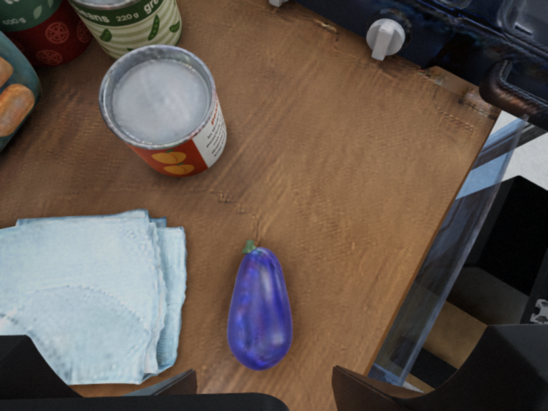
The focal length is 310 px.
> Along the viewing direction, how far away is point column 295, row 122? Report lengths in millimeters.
239 mm
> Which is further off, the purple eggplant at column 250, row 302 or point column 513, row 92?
Point column 513, row 92
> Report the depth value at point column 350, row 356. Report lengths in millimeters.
205 mm
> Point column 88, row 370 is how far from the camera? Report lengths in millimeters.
192 mm
